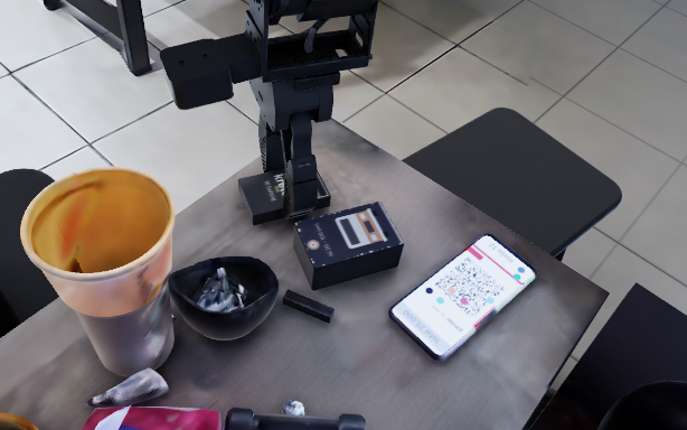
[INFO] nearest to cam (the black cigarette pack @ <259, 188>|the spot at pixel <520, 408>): The spot at pixel <520, 408>.
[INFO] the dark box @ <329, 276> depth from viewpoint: 59 centimetres.
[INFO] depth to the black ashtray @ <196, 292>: 57 centimetres.
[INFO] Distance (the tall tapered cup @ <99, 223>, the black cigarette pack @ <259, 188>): 21 centimetres.
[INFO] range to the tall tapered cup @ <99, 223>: 48 centimetres.
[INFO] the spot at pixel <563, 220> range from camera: 104 centimetres.
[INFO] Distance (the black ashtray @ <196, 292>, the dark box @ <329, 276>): 13 centimetres.
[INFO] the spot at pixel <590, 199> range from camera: 107 centimetres.
